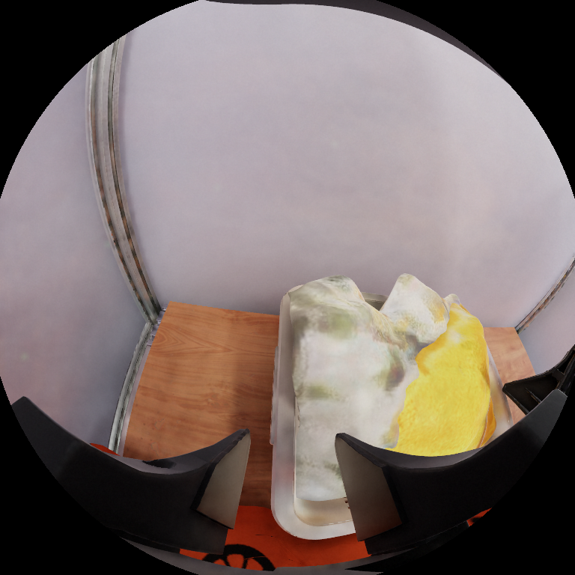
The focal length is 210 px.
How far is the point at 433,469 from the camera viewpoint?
26 millimetres

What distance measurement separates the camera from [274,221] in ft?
0.78

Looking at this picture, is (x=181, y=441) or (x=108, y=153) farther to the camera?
(x=181, y=441)

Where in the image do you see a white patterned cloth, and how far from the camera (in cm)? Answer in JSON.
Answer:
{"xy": [356, 356], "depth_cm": 12.9}

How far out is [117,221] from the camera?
185 mm

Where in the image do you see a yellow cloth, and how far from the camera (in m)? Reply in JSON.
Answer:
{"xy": [464, 414], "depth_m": 0.105}

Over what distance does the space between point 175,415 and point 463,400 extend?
1.000 ft

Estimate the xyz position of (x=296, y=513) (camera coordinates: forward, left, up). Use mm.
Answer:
(85, -6, -162)

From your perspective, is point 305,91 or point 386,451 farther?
point 305,91

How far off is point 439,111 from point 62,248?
1.435ft

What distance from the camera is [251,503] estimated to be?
0.14m

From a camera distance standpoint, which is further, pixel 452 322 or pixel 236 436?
pixel 452 322

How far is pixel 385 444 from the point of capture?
112 millimetres

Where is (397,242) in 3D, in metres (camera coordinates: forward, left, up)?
(0.253, -0.151, 0.062)

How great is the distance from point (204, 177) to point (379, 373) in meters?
0.25

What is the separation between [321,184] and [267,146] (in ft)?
0.23

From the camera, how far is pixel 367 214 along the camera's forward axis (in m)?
0.23

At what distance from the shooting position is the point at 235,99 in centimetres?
13.8

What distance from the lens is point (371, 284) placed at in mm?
310
